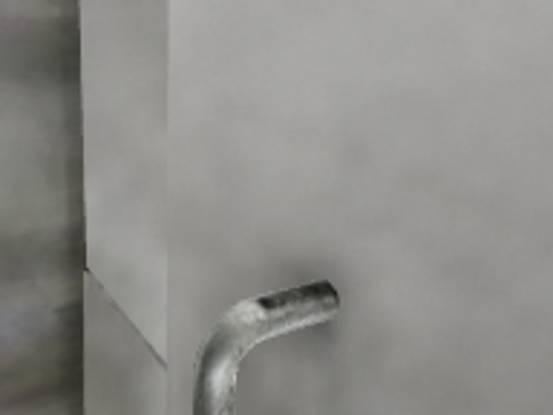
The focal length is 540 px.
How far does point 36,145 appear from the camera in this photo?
29.57 inches

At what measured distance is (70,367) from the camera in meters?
0.893

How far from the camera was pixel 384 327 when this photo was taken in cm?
10.5

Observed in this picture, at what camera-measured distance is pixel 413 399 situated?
0.102 metres

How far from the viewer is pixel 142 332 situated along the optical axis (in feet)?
1.964

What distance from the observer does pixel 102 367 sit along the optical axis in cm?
72.6

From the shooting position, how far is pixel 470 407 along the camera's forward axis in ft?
0.304

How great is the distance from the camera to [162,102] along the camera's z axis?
1.576ft

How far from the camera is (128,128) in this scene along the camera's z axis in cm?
55.8
